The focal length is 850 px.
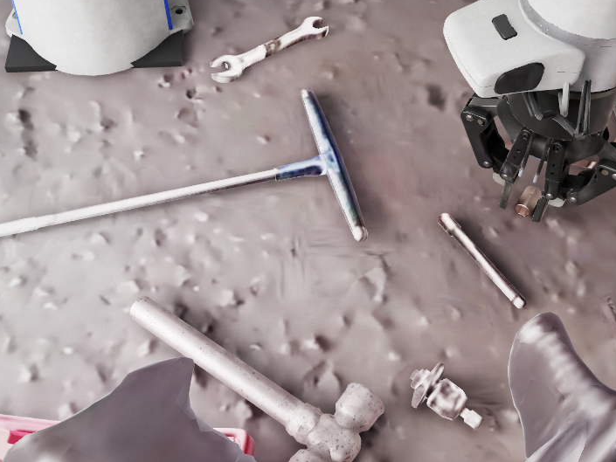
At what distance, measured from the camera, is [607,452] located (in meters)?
0.296

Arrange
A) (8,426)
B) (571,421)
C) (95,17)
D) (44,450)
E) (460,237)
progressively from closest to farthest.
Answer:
(44,450), (571,421), (8,426), (460,237), (95,17)

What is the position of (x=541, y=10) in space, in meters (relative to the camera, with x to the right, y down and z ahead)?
(0.144, -0.136, 0.520)

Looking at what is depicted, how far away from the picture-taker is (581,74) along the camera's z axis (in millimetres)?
535

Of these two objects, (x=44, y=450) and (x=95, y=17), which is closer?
(x=44, y=450)

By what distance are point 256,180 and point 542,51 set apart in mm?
294

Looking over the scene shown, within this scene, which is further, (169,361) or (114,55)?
(114,55)

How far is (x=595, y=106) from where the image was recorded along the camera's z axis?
56.8cm

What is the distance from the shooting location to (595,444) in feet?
0.956

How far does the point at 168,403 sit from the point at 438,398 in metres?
0.399

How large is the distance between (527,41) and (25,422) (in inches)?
16.59

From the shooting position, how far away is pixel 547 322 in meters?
0.307

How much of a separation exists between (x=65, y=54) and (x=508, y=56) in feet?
1.514

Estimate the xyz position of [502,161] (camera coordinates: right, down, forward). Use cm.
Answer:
(15.8, -5.7, 68.3)

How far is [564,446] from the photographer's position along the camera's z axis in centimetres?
28.0

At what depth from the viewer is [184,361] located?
23.3cm

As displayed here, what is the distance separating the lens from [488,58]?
1.738 ft
